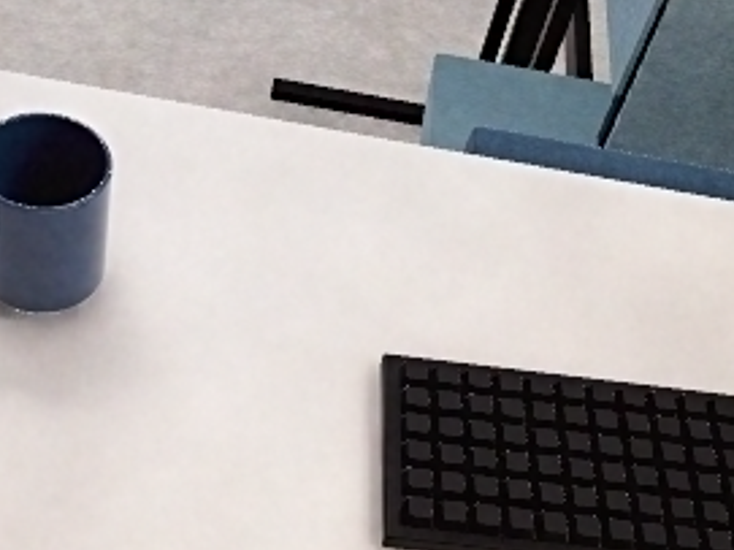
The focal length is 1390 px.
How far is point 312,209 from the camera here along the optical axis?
93.1 centimetres

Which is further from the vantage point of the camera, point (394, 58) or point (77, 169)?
point (394, 58)

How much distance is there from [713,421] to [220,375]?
0.30 meters

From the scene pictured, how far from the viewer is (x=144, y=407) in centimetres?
80.1

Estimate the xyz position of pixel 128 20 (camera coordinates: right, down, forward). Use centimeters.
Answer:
(-36.5, -39.0, 213.3)

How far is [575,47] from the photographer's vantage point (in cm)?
163.7

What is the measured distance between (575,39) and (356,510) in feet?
3.23

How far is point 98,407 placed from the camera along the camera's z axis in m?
0.79

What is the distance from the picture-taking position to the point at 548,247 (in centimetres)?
94.9

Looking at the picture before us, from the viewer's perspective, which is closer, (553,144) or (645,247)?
(645,247)

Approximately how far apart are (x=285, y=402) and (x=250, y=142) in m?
0.22

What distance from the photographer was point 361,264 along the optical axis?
907 millimetres

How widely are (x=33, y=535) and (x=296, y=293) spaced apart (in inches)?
9.34

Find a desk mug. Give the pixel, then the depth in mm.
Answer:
(25, 163), 831 mm

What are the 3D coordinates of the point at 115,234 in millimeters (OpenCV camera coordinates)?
(-161, -26, 884)

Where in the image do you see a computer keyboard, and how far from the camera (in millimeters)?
[613,480], 806 millimeters

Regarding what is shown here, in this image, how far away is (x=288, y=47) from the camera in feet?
7.09

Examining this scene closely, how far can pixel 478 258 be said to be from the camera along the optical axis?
36.63 inches
